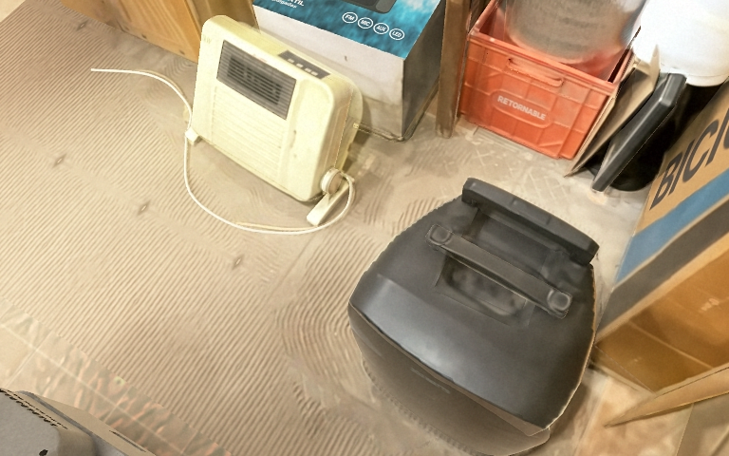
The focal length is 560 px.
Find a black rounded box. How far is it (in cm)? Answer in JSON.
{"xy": [444, 347], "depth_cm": 73.9}
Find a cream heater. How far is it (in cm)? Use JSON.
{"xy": [278, 121], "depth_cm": 132.6}
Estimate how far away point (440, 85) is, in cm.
133.8
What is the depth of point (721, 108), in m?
1.068
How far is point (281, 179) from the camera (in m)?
1.386
